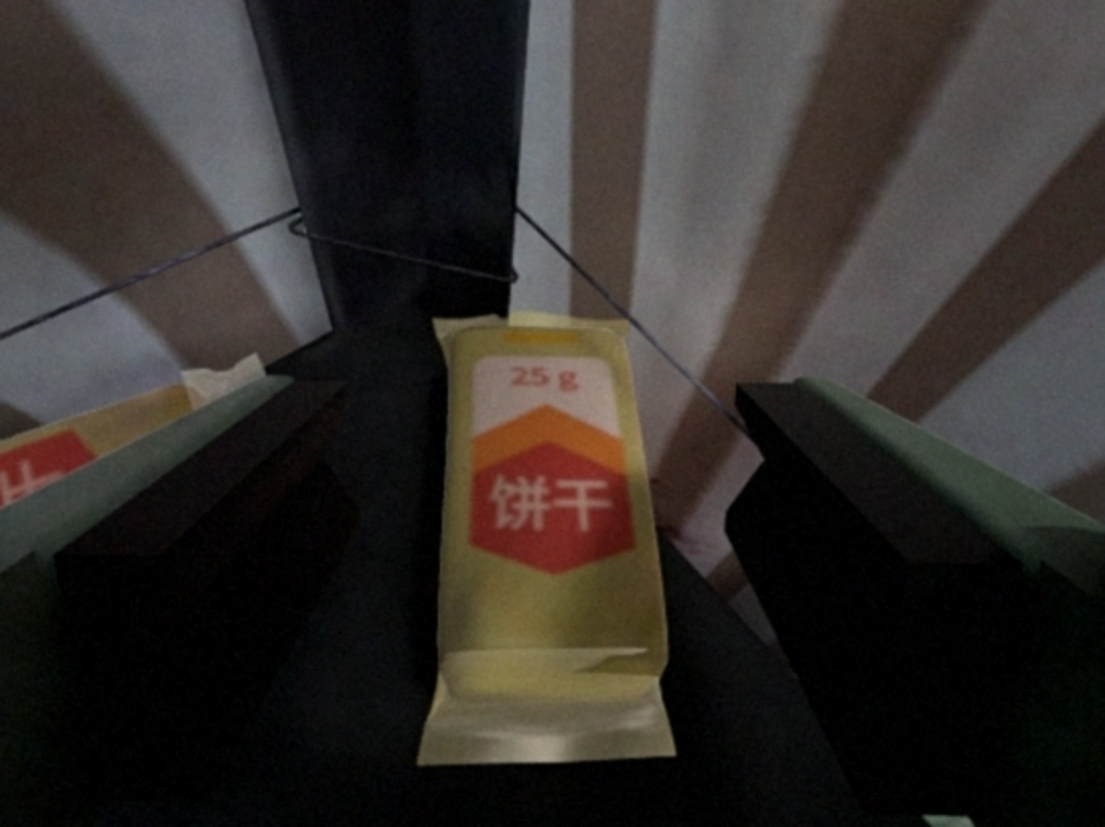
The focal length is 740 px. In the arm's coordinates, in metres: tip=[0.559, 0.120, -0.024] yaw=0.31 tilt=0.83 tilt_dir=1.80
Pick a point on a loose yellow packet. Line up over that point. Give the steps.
Loose yellow packet: pixel (526, 578)
Where the gripper would land: (529, 519)
Gap right in the picture ≈ 0.000 m
Gap up in the picture ≈ -0.010 m
Picture right, in the arm's axes = (cos(yaw), sin(yaw)) = (cos(0.31), sin(0.31)) = (0.952, 0.305)
Picture up, in the arm's axes = (-sin(yaw), cos(yaw)) = (-0.305, 0.952)
Move = gap right * picture right + gap up * picture up = 0.000 * (0.952, 0.305) + (-0.010) * (-0.305, 0.952) = (0.003, -0.010) m
Goal = tip + move = (0.559, 0.120) + (0.003, -0.010) = (0.562, 0.110) m
Distance to move = sqrt(0.003^2 + (-0.010)^2) = 0.010 m
Lined up before moving (within 0.02 m)? 0.010 < 0.02, so yes
